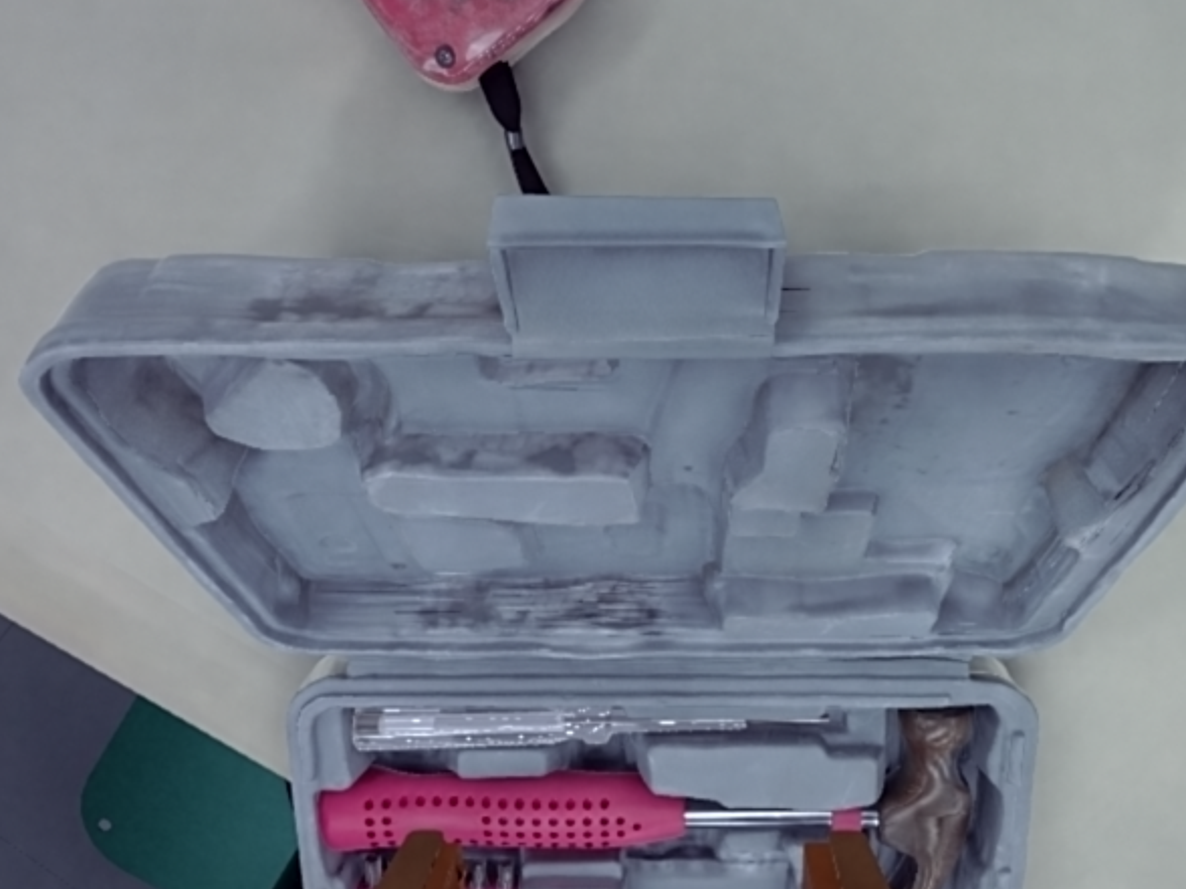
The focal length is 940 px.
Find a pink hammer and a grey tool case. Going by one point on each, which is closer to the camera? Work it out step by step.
Pink hammer: at (920, 803), depth: about 25.0 cm
Grey tool case: at (942, 416), depth: about 18.2 cm
Depths: 18.2 < 25.0
Answer: grey tool case
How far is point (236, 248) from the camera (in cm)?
23.8
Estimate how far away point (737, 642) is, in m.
0.233
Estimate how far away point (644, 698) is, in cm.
24.1
